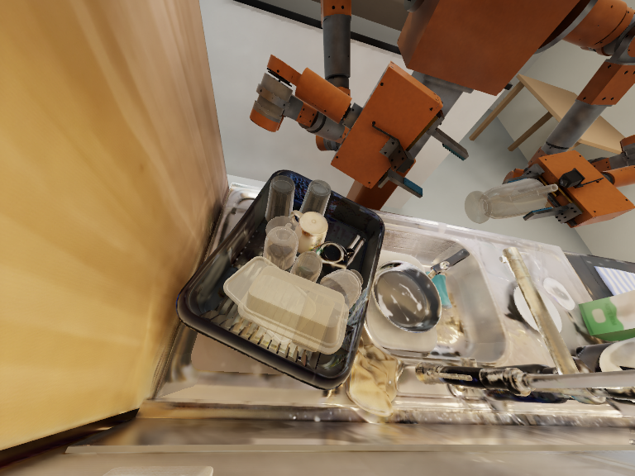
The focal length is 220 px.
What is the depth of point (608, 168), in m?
0.525
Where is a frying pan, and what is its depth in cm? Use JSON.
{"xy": [395, 283], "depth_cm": 65.6}
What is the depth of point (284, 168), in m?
1.662
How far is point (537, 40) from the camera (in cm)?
49.2
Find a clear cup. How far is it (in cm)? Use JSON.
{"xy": [286, 241], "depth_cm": 40.9}
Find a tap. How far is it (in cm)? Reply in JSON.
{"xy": [569, 375], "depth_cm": 19.7}
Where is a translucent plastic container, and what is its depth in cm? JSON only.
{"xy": [305, 312], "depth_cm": 35.0}
